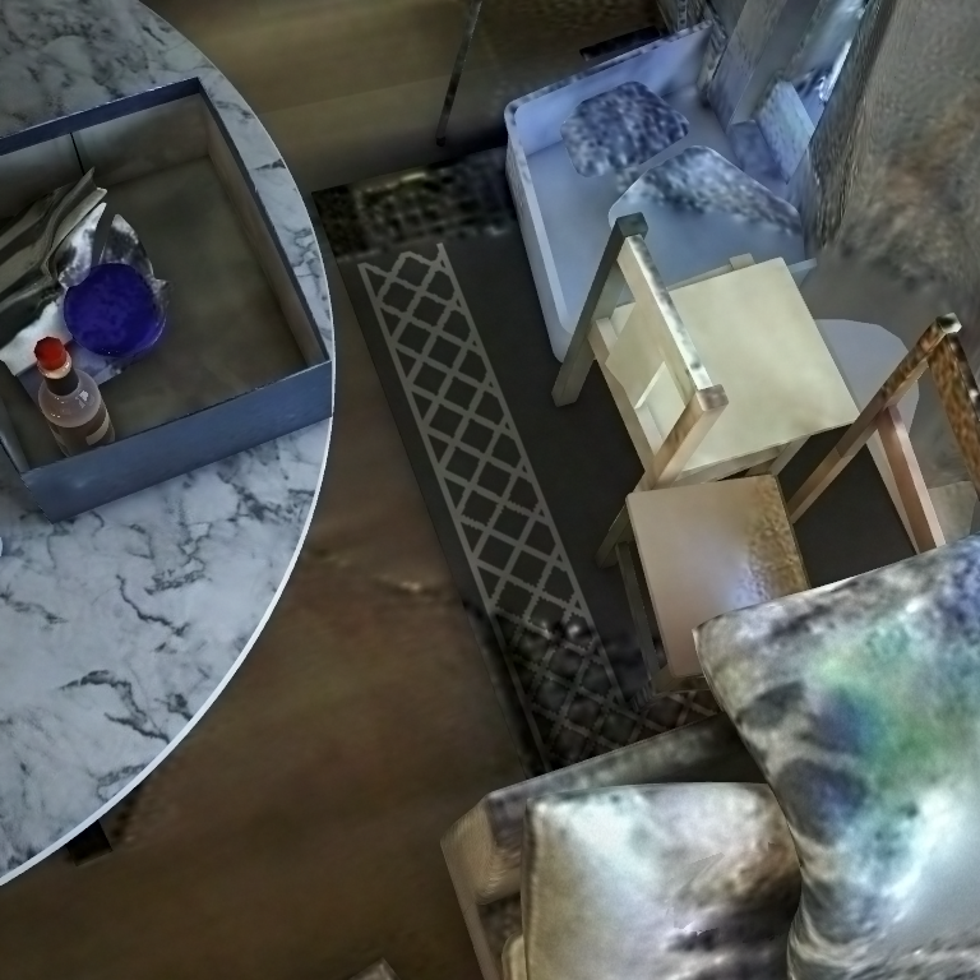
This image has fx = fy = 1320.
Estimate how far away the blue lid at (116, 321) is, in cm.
117.7
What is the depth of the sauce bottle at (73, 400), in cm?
103.4
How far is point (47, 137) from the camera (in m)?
1.163
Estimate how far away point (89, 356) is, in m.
1.161
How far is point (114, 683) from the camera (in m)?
1.097
